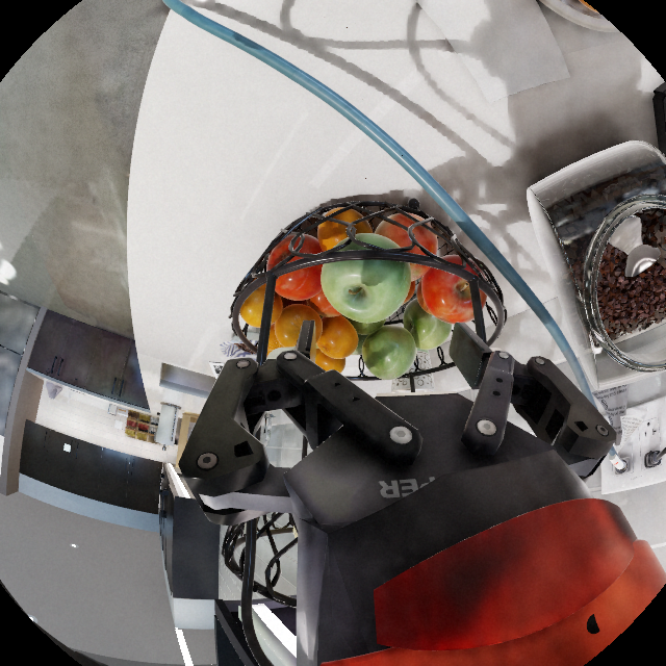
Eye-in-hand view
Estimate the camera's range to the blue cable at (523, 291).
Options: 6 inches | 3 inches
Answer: 6 inches
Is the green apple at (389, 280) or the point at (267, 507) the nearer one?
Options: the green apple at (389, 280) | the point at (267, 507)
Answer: the point at (267, 507)
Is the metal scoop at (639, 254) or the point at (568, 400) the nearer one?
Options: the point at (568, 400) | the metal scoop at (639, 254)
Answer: the point at (568, 400)
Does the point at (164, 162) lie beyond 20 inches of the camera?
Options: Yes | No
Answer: No
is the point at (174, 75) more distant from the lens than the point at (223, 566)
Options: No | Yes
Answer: No
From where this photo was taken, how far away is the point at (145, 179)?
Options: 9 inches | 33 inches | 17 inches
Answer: 9 inches
